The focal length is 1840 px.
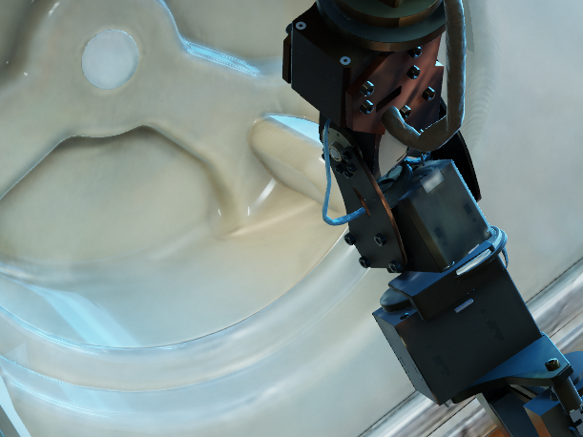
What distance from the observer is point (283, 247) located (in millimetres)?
873

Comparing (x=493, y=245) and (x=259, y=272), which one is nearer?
(x=493, y=245)

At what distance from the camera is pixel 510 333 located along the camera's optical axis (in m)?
0.72

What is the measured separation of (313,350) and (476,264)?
14.0 centimetres

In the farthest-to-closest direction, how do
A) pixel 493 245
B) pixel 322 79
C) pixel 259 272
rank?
pixel 259 272 > pixel 493 245 > pixel 322 79

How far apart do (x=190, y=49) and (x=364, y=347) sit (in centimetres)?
16.8

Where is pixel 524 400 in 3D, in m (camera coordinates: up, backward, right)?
(-0.074, -0.746, 0.095)

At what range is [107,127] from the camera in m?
0.86

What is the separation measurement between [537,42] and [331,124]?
0.529ft

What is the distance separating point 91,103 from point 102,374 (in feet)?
0.44

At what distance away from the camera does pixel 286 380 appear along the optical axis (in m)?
0.81

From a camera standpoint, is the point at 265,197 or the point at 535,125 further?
the point at 265,197

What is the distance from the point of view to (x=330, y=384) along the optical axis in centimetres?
82.0

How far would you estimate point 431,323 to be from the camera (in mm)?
711

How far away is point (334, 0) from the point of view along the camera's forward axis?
2.102 feet

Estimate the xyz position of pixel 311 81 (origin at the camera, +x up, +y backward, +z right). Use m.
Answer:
(0.049, -0.656, 0.007)

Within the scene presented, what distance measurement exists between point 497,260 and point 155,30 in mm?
229

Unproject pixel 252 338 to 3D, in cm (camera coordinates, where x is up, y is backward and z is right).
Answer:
(-5.4, -82.7, -1.8)

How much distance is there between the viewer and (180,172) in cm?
90.1

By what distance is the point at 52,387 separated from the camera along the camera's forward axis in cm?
77.2

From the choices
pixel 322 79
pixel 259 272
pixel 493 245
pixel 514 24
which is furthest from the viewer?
pixel 259 272

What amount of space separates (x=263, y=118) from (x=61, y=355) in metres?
0.17
